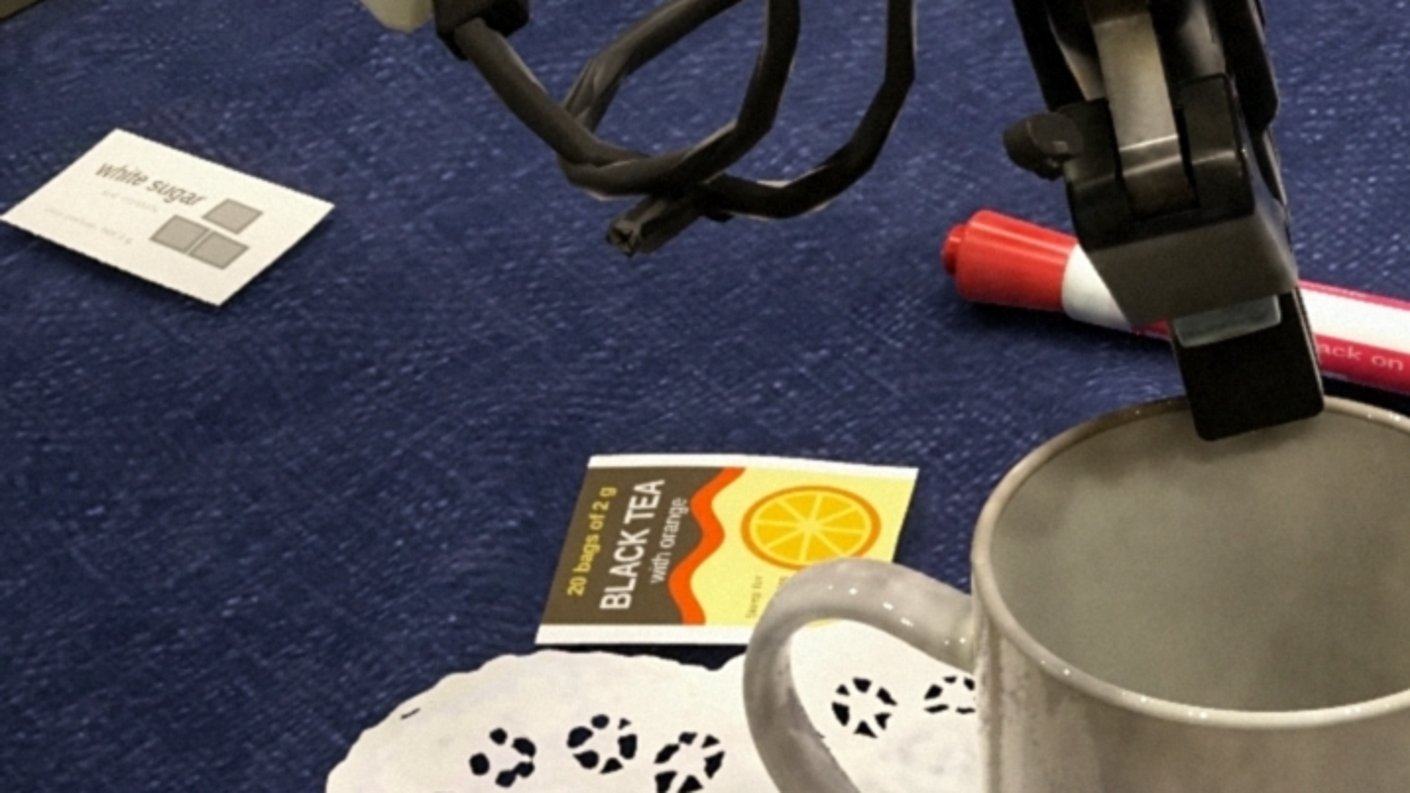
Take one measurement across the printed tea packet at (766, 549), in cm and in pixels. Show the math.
Real size ≈ 6.4 cm
Endpoints: (562, 549), (894, 549)
Apparent size = 894 - 562 = 332 px
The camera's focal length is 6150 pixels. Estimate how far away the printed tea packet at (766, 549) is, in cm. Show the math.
Depth = focal length × real size / apparent size = 6150 × 6.4 / 332 = 118.6 cm
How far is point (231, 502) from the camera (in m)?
1.199
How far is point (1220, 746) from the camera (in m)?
0.935
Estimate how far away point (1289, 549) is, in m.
1.019
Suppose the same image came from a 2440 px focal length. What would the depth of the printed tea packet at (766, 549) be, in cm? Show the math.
Depth = focal length × real size / apparent size = 2440 × 6.4 / 332 = 47.0 cm
